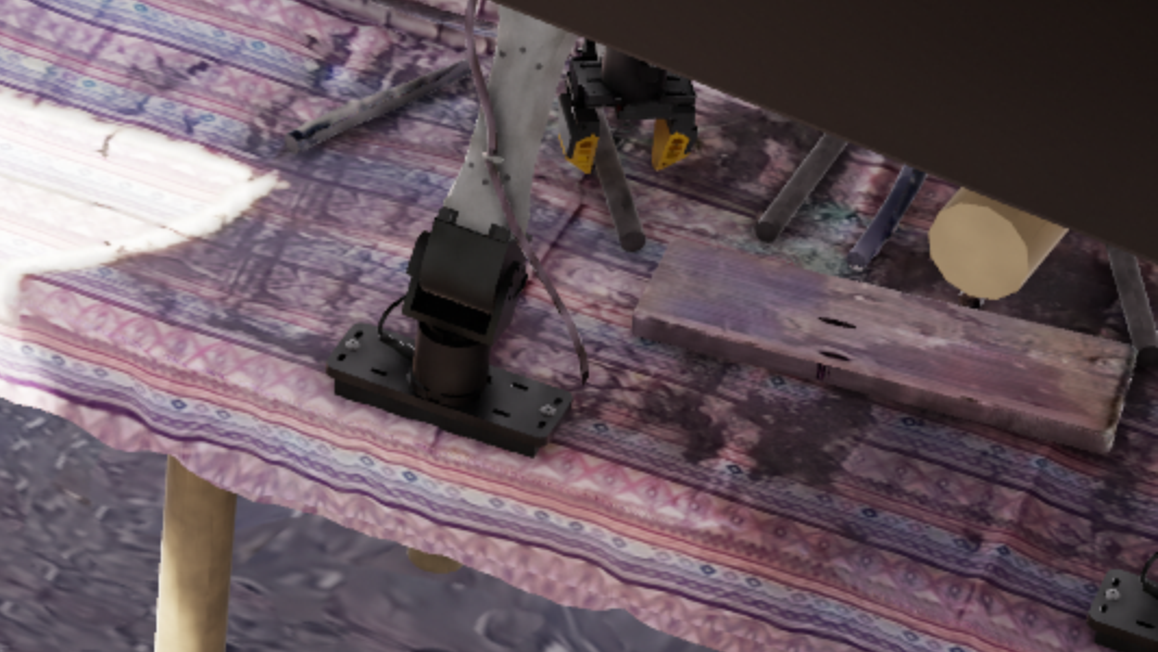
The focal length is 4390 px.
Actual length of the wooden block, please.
42 centimeters
